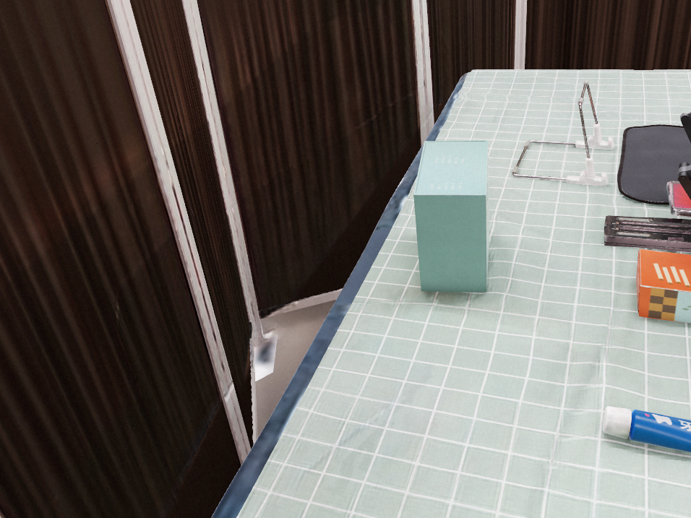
**Question:** Distance of the wire stand at (589, 177) from the lens?
**Answer:** 1189 mm.

**Question:** What's the depth of the orange box at (674, 295) in this frame?
**Answer:** 875 mm.

**Question:** whether the point at (607, 211) is farther from the viewer than the teal box at (459, 243)
**Answer:** Yes.

**Question:** Estimate the distance between the camera and the black folded laptop stand at (680, 239).
**Answer:** 1014 mm.

**Question:** Say the depth of the point at (493, 272).
**Answer:** 1018 mm.

**Question:** Distance of the black folded laptop stand at (680, 239) relative to the wire stand at (589, 177)?
**Answer:** 220 mm.

